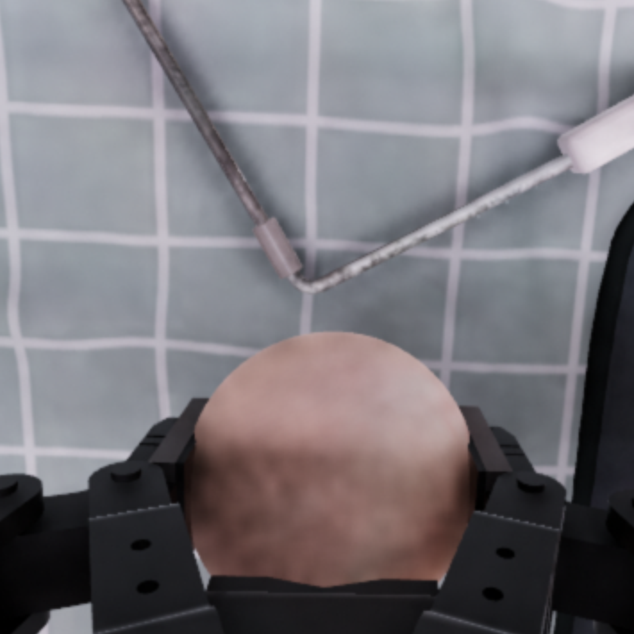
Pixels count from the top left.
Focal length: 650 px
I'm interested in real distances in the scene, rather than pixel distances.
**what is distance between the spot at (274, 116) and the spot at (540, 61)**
The distance of the spot at (274, 116) from the spot at (540, 61) is about 0.083 metres.

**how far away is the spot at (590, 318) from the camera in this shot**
The spot at (590, 318) sits 0.210 metres from the camera.

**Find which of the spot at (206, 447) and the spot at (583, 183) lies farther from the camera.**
Of the spot at (206, 447) and the spot at (583, 183), the more distant from the viewpoint is the spot at (583, 183).

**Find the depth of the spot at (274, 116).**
The range from the camera to the spot at (274, 116) is 0.201 metres.

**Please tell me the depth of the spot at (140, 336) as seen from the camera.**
From where the picture was taken, the spot at (140, 336) is about 0.220 metres away.

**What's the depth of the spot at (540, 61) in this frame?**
From where the picture was taken, the spot at (540, 61) is about 0.191 metres away.

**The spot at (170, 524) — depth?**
From where the picture was taken, the spot at (170, 524) is about 0.091 metres away.

